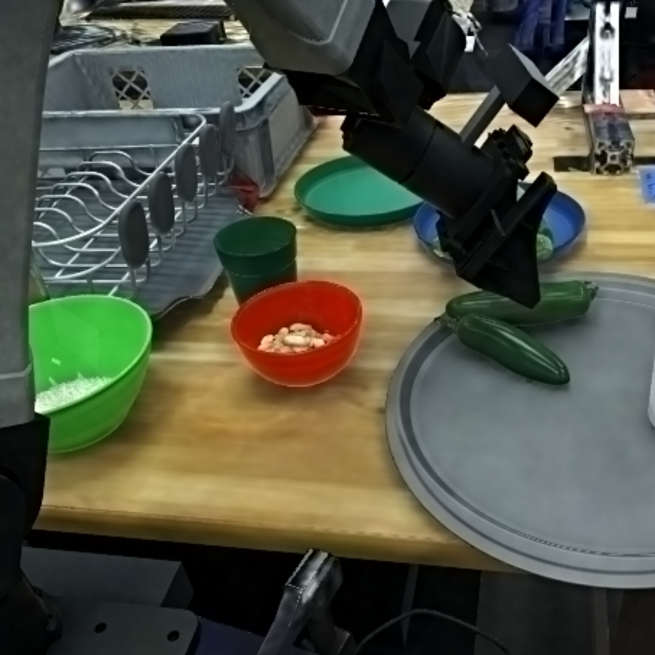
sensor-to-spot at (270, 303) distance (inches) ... 25.6
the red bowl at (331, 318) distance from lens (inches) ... 25.7
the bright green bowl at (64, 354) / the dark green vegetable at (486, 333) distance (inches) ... 14.4
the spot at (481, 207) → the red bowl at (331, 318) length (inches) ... 7.1
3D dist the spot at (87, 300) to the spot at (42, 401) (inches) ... 3.6
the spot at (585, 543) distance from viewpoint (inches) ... 17.3
